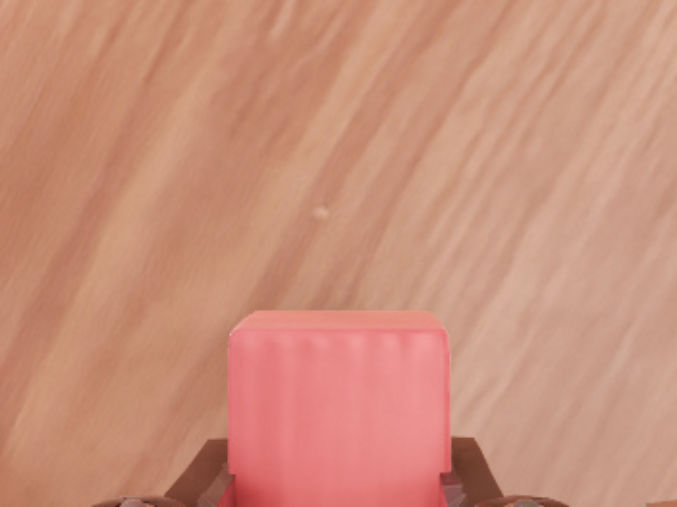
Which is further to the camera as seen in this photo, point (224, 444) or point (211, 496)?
point (224, 444)

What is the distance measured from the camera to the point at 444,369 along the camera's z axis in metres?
0.111

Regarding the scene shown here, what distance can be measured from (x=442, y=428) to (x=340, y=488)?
0.051 feet

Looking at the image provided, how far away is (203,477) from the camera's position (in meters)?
0.110

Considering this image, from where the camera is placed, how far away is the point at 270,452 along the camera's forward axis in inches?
4.40

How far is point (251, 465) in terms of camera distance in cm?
11.2

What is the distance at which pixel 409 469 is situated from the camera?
0.365 feet

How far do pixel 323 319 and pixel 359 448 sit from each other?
2.1 cm

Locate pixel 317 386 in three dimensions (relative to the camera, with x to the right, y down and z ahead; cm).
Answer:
(-0.3, 1.8, 11.1)

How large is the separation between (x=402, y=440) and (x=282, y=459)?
1.6cm

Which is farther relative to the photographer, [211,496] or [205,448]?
[205,448]

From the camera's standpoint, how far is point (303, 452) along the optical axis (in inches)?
4.39

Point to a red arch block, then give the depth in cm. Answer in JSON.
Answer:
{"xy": [324, 467], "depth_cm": 11.2}

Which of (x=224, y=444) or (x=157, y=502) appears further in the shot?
(x=224, y=444)

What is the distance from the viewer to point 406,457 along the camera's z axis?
0.111 meters

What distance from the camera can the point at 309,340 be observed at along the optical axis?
0.111 meters

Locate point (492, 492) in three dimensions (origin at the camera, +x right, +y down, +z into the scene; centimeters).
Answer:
(1.9, 2.9, 10.3)
